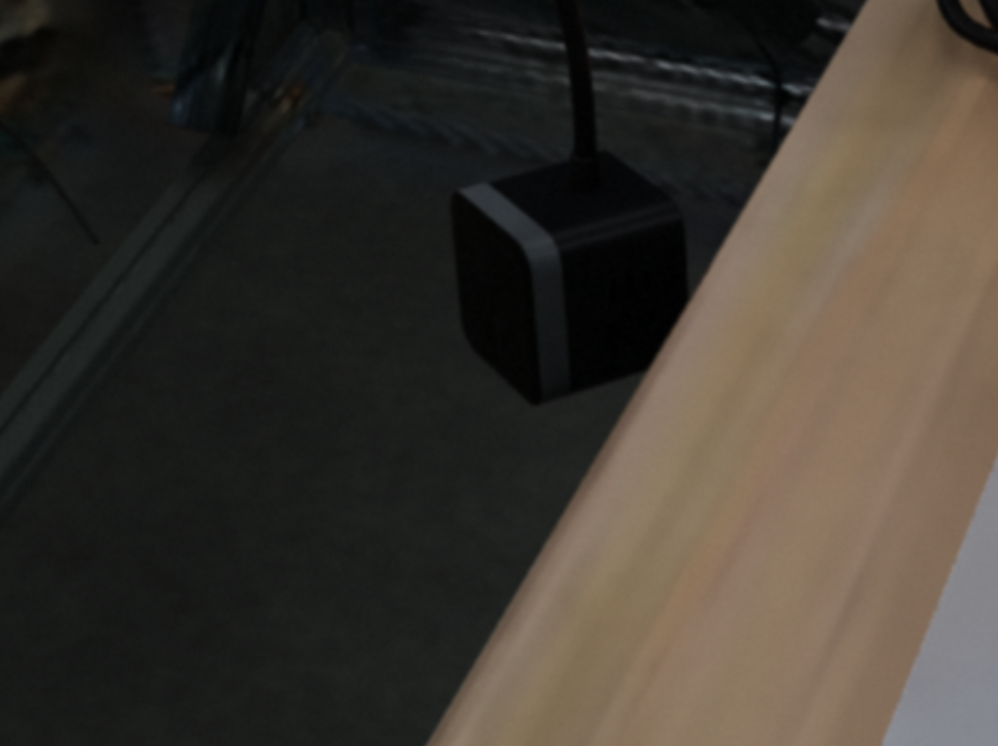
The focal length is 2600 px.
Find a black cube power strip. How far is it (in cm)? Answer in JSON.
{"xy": [575, 240], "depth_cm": 81.7}
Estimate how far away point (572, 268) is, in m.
0.817
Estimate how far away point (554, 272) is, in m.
0.814
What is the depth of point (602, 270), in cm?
82.3
